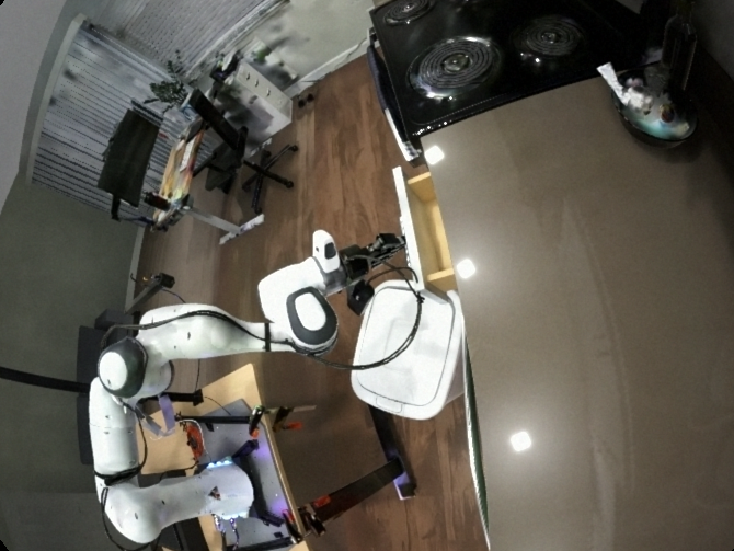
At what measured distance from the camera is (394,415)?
55.97 inches

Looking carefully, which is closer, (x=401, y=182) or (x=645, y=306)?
(x=645, y=306)

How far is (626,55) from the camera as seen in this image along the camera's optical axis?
38.6 cm

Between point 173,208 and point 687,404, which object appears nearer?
point 687,404

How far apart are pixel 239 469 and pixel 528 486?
70.1 cm

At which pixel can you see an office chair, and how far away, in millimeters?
(236, 159), 1904 millimeters

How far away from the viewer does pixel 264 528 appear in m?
0.657

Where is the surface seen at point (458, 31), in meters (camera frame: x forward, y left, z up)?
(0.638, -0.243, 0.653)

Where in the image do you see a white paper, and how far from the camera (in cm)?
[657,79], 30.2 cm

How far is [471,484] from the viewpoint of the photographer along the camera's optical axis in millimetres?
1138

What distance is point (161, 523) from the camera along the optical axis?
39.4cm

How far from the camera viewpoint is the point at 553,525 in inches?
12.12

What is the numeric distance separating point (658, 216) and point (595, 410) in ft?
1.032

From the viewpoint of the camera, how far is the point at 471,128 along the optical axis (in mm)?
553

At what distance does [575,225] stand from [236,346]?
25.94 inches

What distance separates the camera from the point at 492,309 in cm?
45.9

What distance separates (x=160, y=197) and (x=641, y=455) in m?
2.413

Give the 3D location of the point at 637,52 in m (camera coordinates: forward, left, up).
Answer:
(0.357, -0.561, 0.464)

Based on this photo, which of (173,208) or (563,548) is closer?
(563,548)
